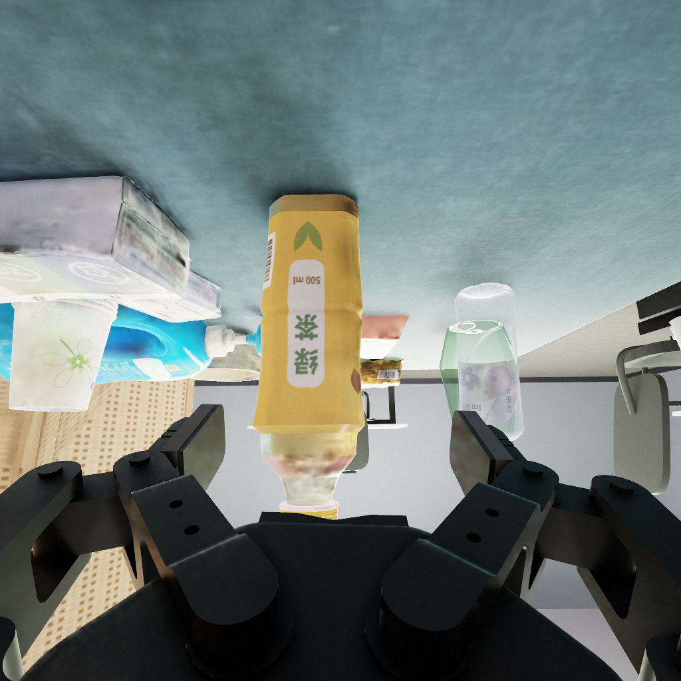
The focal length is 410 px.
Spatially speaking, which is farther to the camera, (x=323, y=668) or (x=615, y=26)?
(x=615, y=26)

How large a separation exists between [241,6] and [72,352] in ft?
0.93

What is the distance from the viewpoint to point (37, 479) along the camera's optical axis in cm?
9.3

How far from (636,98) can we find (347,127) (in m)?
0.13

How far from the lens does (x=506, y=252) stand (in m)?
0.33

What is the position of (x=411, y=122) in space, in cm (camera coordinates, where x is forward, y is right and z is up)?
(19.2, 3.3, 10.3)

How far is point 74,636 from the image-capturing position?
0.06m

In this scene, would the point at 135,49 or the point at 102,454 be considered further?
the point at 102,454

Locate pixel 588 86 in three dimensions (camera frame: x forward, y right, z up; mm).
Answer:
(173, 106, 108)

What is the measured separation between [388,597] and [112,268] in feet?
0.76

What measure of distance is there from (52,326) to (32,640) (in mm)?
295

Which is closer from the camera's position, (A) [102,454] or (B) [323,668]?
(B) [323,668]

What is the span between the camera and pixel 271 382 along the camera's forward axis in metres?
0.21

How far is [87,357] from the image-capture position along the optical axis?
332 mm

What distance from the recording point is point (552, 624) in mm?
62

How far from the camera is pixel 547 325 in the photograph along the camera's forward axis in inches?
21.35

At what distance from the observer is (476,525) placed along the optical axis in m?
0.07
